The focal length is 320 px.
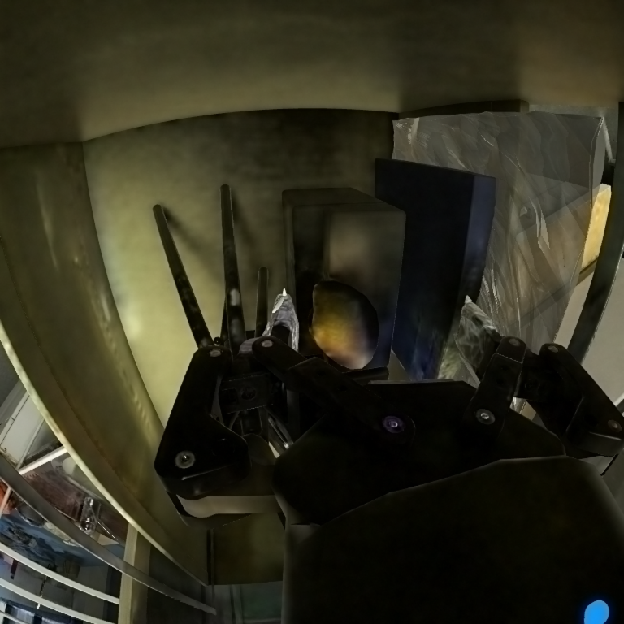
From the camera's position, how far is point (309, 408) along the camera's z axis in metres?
0.099

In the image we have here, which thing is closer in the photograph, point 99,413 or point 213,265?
point 99,413

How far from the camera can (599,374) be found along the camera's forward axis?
40.2 cm

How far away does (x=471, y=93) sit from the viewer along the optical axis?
0.462ft

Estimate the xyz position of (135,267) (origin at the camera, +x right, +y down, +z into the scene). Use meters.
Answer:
(-0.186, -0.047, 0.301)

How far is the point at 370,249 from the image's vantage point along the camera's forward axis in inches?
8.05

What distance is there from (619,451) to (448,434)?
0.063 m

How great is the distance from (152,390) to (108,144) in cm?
30.1

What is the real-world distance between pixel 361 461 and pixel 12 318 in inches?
8.70

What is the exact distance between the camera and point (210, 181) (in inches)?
10.89

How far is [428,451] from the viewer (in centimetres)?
7.1

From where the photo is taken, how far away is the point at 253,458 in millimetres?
124

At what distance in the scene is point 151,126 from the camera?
0.782 ft

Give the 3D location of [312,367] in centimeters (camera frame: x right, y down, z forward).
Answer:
(0.0, 1.6, 9.4)

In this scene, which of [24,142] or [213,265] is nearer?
[24,142]

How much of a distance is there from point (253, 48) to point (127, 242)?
26.2cm

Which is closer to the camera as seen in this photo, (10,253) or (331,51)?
(331,51)
